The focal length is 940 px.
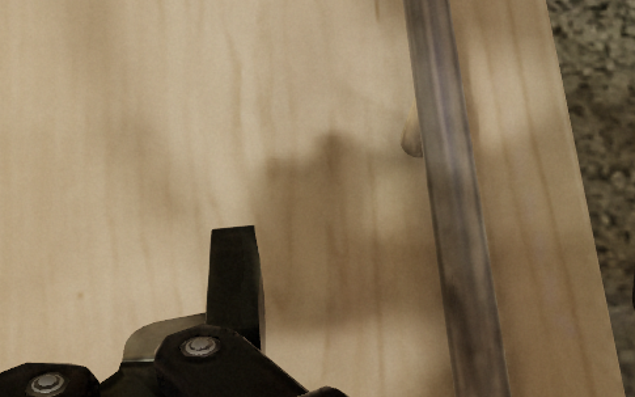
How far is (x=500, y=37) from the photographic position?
276mm

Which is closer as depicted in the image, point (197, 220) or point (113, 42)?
point (197, 220)

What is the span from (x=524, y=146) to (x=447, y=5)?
4.7 centimetres

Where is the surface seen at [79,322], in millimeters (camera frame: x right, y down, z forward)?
(-58, 30, 228)

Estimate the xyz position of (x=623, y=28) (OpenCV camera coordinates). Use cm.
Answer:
(21.1, -11.7, 65.7)

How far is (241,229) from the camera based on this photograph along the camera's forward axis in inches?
6.15

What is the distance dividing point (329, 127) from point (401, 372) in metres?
0.070

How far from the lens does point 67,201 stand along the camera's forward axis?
0.792 feet

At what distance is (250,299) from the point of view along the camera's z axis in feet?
0.439

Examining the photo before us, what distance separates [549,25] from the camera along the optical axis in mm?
279

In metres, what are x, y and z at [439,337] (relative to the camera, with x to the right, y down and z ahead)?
(0.030, 0.035, 0.235)

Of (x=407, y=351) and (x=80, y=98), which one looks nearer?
(x=407, y=351)

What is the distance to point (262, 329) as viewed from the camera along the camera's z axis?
0.137m

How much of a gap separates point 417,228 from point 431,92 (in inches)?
1.52

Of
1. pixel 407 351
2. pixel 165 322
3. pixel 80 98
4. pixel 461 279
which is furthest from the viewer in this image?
pixel 80 98

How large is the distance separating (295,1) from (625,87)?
0.419m

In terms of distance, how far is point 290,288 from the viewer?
237 mm

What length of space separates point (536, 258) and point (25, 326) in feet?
0.426

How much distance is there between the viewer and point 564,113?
0.266 m

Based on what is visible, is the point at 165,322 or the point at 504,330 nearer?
the point at 165,322

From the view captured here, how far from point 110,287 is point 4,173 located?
0.042m

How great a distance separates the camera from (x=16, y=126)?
0.249 meters

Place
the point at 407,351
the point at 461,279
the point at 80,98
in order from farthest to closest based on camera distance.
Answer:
the point at 80,98 → the point at 407,351 → the point at 461,279
